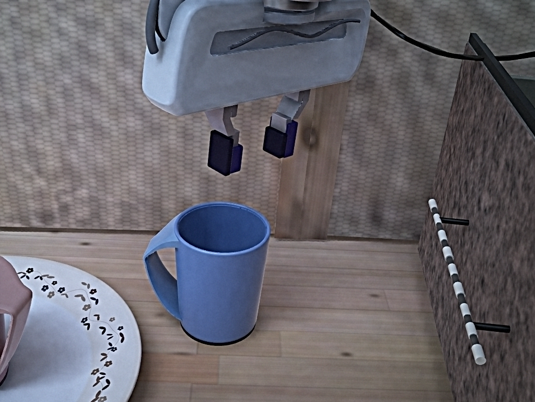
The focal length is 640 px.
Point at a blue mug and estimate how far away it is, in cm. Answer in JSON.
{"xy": [222, 281], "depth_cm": 51.5}
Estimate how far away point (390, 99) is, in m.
0.624
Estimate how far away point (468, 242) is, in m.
0.473
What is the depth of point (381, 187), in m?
0.674
